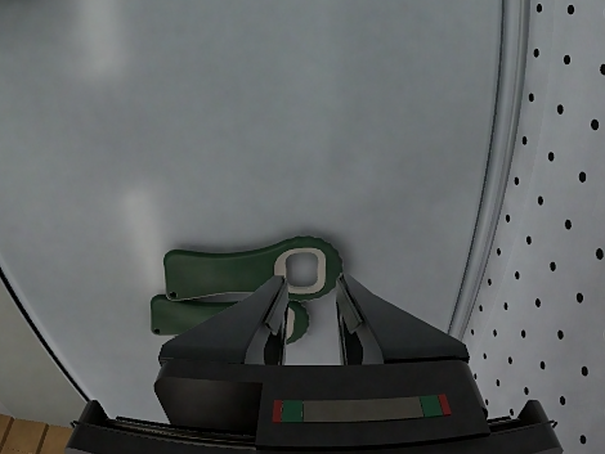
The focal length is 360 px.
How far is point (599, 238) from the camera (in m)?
0.119
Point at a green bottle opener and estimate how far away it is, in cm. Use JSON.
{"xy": [198, 266], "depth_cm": 19.5}
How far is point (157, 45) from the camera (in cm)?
13.2
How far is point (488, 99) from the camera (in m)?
0.156
